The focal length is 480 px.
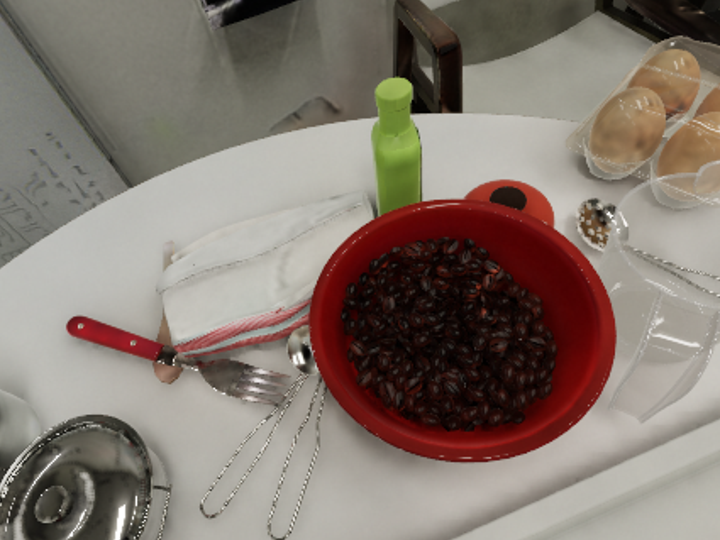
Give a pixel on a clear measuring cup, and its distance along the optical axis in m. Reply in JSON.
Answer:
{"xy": [671, 237], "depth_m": 0.302}

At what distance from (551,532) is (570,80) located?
0.959m

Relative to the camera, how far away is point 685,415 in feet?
0.926

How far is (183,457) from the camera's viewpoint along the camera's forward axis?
11.63 inches

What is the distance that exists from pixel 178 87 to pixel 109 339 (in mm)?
902

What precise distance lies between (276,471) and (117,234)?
26.3 cm

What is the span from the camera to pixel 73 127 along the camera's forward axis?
101.6 cm

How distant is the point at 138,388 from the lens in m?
0.326

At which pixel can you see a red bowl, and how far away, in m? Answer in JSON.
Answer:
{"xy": [583, 329], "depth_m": 0.270}

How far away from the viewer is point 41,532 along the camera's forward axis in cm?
23.1

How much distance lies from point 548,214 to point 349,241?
13.3 cm

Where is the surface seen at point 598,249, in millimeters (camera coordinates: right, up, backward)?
(159, 13, -339)

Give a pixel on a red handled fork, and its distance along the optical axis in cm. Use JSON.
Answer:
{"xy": [217, 371], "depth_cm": 32.0}

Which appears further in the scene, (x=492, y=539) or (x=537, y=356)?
(x=537, y=356)

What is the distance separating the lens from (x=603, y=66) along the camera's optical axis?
38.73 inches

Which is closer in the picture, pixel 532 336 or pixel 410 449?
pixel 410 449

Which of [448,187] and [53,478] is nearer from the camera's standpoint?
[53,478]

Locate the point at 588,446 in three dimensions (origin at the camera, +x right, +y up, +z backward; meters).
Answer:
(0.126, -0.099, -0.278)

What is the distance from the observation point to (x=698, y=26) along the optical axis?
88.3 cm

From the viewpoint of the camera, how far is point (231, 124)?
1.190m
